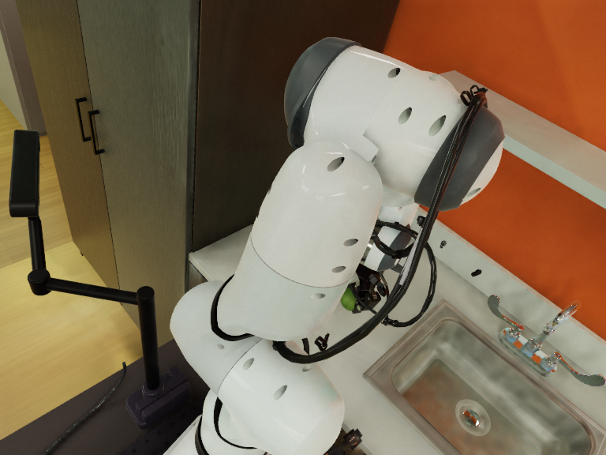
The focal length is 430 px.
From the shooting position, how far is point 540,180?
104.0 centimetres

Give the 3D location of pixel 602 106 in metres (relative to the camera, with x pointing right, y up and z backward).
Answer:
(0.619, 0.250, -0.896)

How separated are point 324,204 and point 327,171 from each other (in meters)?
0.027

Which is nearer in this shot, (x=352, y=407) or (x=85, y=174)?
(x=352, y=407)

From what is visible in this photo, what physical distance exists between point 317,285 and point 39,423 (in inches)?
27.99

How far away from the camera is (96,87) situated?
1.129 meters

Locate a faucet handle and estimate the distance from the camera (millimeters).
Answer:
(595, 377), 999 millimeters

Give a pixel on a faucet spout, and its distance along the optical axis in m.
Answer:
[566, 313], 0.934 m

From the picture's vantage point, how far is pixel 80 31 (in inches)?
42.10

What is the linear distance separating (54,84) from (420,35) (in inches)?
43.73

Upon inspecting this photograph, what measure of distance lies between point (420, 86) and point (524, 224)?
87.9 cm

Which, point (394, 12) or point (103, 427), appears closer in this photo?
point (103, 427)

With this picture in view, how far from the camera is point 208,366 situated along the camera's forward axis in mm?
498

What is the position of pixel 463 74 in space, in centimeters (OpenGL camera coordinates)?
(39.8, 37.8, -107.4)

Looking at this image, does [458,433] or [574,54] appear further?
[458,433]

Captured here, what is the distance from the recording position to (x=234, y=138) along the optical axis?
99.2cm

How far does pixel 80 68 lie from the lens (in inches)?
45.49

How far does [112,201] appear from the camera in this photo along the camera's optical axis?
139.9cm

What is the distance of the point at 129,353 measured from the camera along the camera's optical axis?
1814 millimetres
